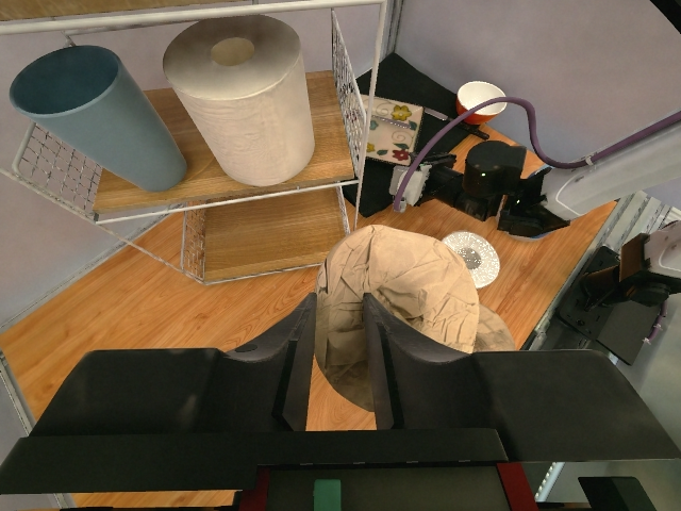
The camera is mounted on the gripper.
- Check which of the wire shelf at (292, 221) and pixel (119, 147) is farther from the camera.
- The wire shelf at (292, 221).
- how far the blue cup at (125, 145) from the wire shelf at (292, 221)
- 33.4 cm.
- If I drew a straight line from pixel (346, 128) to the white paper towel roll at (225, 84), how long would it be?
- 16.1 cm.
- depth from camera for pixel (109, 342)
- 45.3 cm.
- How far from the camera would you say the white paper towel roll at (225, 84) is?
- 18.5 cm.
